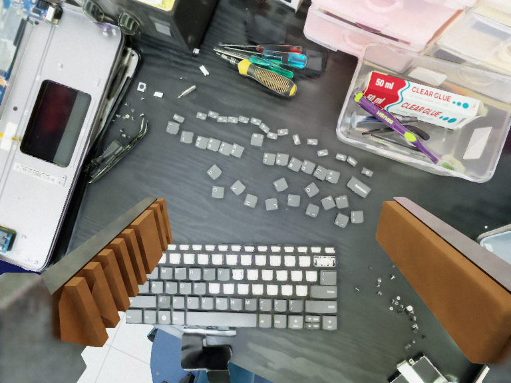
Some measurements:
<question>How far are the gripper fingertips from the point at (240,258)? No need to be exact.</question>
<answer>23 cm</answer>
<question>Report the distance the white red glue carton seen at (464,112) lies ahead of the fingertips along the gripper's heading. No need to be exact.</question>
<answer>22 cm</answer>
<question>How far vertically does the blue screwdriver seen at (299,60) sit from the gripper's forward line, in the gripper's own frame? No need to be exact.</question>
<answer>8 cm up</answer>
<question>For a straight-on approach to the purple toothbrush seen at (382,116), what lateral and vertical repositioning does the gripper need first? No need to be exact.</question>
<answer>14 cm to the right, then 2 cm up</answer>
<question>Relative to the hand, does the blue screwdriver seen at (299,60) fall on the left or right?</question>
<answer>Right</answer>
<question>What's the along-axis gap between the gripper tips and the purple toothbrush seen at (382,116)? No need to be exact.</question>
<answer>23 cm</answer>
<question>How much lateral travel brings the tool tip in line with the white red glue carton seen at (464,112)? No need to be exact.</question>
<answer>22 cm to the right</answer>
